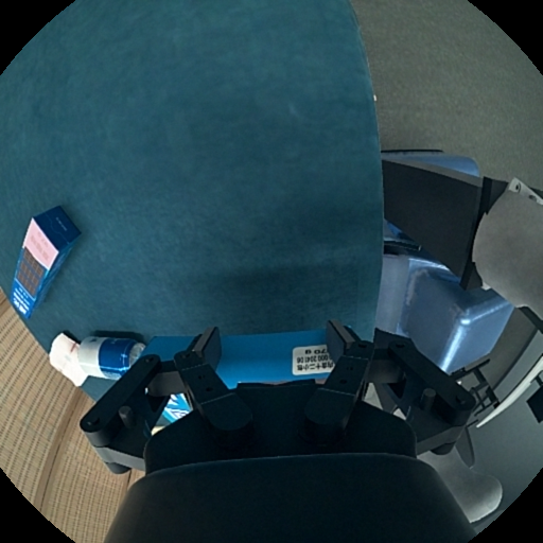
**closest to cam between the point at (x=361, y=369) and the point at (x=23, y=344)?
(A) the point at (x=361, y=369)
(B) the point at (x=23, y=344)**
A

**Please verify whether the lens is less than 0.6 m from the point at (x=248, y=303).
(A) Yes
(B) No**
A

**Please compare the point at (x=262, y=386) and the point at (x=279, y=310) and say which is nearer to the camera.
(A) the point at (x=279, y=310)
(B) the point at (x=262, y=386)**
B

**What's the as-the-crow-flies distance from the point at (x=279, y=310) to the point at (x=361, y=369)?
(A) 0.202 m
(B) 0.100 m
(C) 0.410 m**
A

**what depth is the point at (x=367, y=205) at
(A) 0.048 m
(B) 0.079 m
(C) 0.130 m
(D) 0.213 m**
D

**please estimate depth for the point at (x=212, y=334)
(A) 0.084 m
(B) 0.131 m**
B

